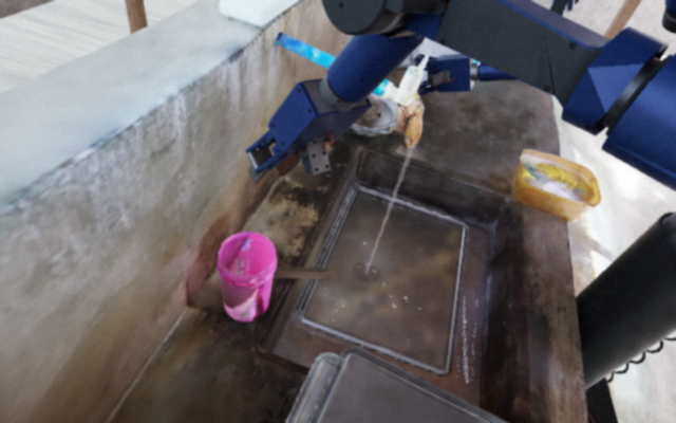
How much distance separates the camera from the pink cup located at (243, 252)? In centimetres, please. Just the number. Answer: 68.8
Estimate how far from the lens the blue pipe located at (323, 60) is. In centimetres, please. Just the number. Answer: 65.5
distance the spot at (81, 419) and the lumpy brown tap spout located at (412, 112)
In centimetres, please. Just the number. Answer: 61.1
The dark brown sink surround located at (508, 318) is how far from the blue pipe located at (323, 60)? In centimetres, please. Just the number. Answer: 60.2
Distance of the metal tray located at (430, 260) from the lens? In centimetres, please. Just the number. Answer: 101.6
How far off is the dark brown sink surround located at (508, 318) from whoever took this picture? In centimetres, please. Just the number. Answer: 81.3
